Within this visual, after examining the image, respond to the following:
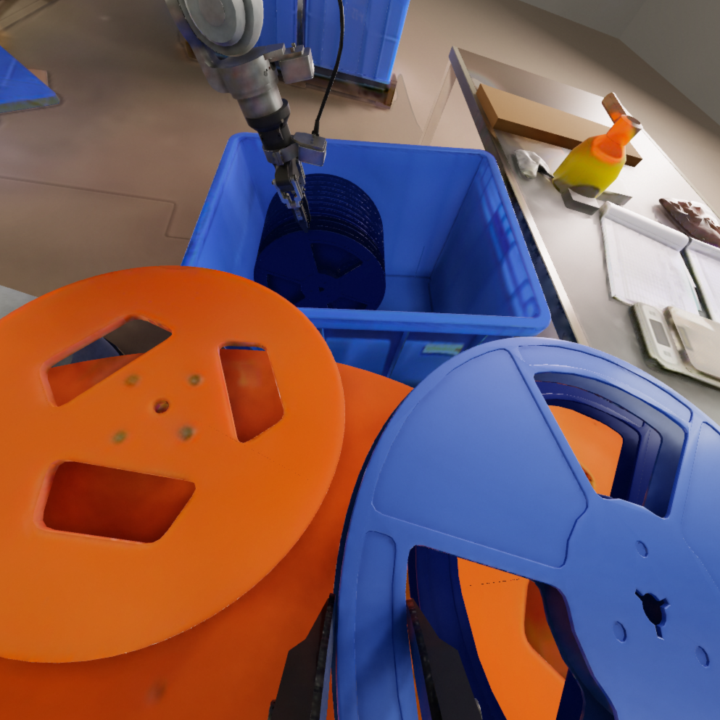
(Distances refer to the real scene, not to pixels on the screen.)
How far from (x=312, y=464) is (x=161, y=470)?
4.03 inches

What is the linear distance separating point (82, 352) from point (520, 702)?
29.00 inches

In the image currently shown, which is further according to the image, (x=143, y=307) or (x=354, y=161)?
(x=354, y=161)

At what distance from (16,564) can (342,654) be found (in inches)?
7.62

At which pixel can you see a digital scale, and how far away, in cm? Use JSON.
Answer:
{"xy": [708, 345], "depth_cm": 51.3}

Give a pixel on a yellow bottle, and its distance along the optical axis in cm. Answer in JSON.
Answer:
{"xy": [583, 172], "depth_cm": 66.0}

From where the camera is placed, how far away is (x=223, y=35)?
0.340 metres

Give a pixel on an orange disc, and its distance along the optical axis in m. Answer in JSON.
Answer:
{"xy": [35, 588], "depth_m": 0.160}

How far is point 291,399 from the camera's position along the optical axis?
0.240m

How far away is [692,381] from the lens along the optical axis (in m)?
0.495

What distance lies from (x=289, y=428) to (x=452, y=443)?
0.415ft

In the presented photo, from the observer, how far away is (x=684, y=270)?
654mm

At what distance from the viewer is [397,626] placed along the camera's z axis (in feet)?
0.395

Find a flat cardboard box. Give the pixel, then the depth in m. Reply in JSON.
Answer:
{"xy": [570, 127], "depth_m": 0.872}

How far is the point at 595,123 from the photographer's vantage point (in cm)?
94.3

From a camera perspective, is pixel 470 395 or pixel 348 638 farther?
pixel 470 395

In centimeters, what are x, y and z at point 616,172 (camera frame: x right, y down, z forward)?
(58.6, -42.6, 65.3)

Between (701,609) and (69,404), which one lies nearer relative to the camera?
(701,609)

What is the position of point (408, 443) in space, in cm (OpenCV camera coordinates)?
(2.7, 4.7, 16.0)

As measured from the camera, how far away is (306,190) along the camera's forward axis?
66.8 centimetres

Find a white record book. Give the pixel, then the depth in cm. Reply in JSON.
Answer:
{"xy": [655, 265], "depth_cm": 63.6}

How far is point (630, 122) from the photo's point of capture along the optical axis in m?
0.597
